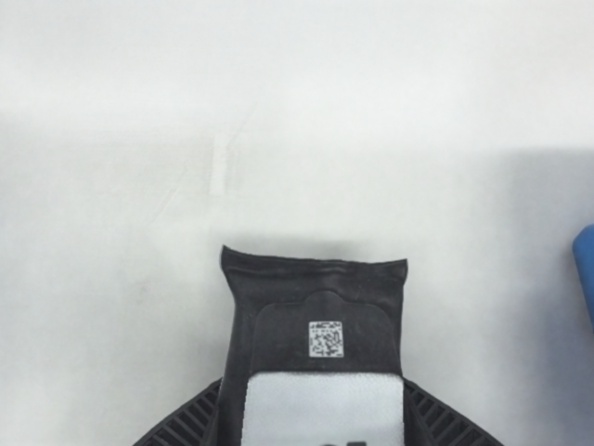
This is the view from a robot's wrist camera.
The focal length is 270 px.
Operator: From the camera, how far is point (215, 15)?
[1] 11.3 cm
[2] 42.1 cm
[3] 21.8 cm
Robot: [3] 21.8 cm
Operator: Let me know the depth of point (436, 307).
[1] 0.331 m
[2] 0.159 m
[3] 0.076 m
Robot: [2] 0.159 m
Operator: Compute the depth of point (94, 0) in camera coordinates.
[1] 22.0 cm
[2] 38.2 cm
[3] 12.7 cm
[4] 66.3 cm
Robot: [1] 22.0 cm
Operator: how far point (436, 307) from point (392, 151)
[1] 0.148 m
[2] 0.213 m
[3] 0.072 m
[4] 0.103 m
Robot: [4] 0.103 m
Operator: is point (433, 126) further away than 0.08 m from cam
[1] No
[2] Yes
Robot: [2] Yes
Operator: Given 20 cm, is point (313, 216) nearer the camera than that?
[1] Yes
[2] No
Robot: [1] Yes
